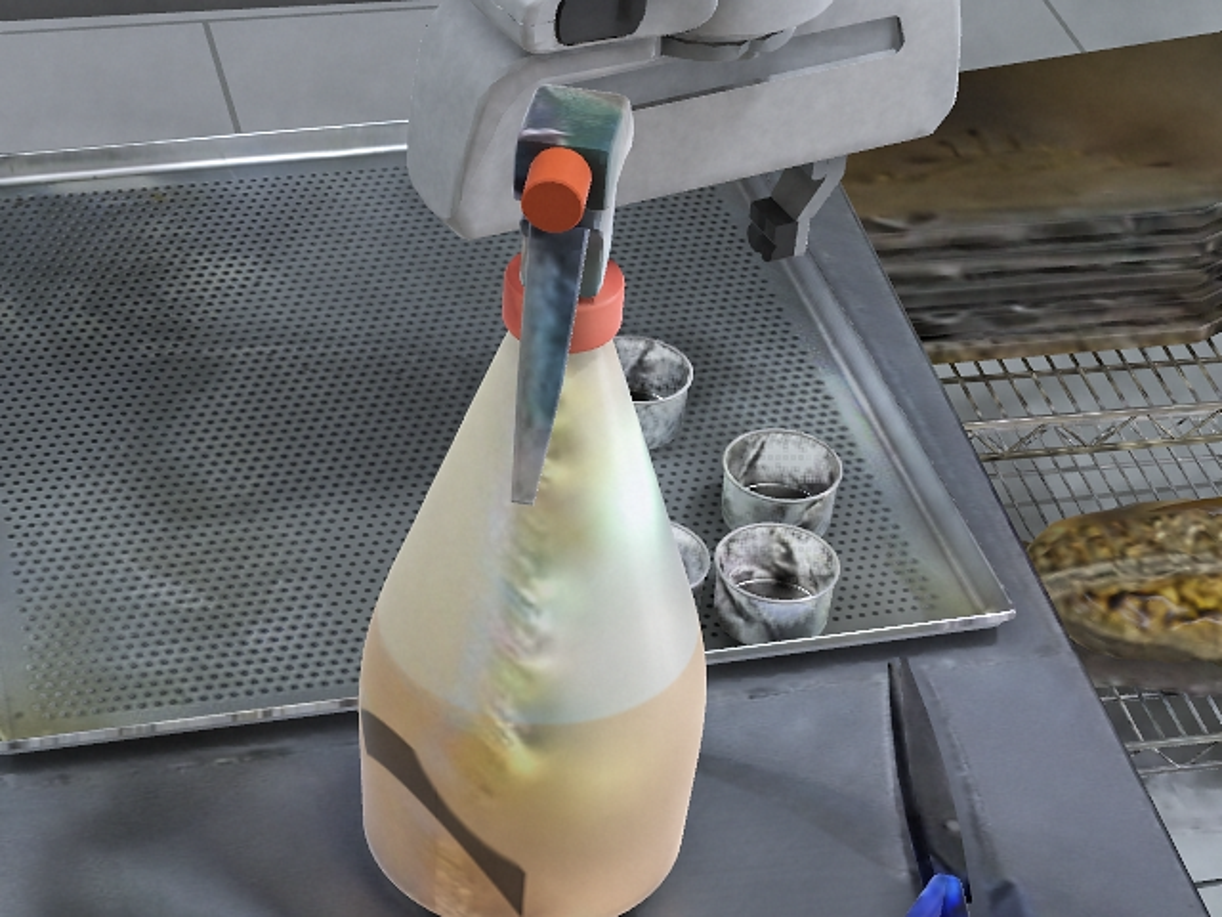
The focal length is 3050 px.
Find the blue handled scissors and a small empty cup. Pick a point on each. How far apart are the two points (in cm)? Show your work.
Blue handled scissors: pixel (944, 879), depth ≈ 94.2 cm
Small empty cup: pixel (778, 572), depth ≈ 106.0 cm
Gap across the image ≈ 10.1 cm
Depth gap = 106.0 - 94.2 = 11.8 cm
Distance = √(gap across the image² + depth gap²) = √(10.1² + 11.8²) = 15.5 cm
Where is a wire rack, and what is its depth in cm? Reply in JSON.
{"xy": [1169, 575], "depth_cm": 225.9}
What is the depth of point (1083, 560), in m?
2.270
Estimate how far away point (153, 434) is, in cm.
110.4
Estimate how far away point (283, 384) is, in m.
1.134
